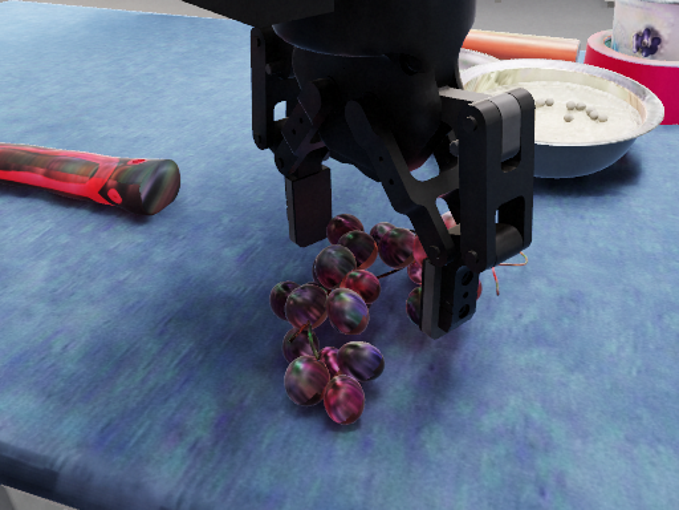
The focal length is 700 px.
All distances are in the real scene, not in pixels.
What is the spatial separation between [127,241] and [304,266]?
10.3 centimetres

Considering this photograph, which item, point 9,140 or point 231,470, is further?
point 9,140

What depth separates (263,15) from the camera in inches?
6.96

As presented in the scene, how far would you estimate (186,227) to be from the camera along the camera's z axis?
399 millimetres

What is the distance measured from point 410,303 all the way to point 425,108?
0.317 feet

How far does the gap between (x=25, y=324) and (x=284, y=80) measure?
16.5 centimetres

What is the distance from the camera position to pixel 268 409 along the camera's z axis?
0.277 m

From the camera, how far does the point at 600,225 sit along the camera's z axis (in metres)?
0.395

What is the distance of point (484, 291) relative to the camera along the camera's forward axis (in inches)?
13.48

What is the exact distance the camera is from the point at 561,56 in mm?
617

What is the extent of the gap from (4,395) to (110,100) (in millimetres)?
347

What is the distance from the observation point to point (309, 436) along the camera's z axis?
26.5 cm

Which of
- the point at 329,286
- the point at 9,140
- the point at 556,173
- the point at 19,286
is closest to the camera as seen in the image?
the point at 329,286

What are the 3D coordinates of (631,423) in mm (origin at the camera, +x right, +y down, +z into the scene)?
(113, 65, 269)

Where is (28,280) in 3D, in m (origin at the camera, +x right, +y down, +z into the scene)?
(-0.159, 0.013, 0.356)

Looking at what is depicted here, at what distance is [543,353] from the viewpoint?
303 mm
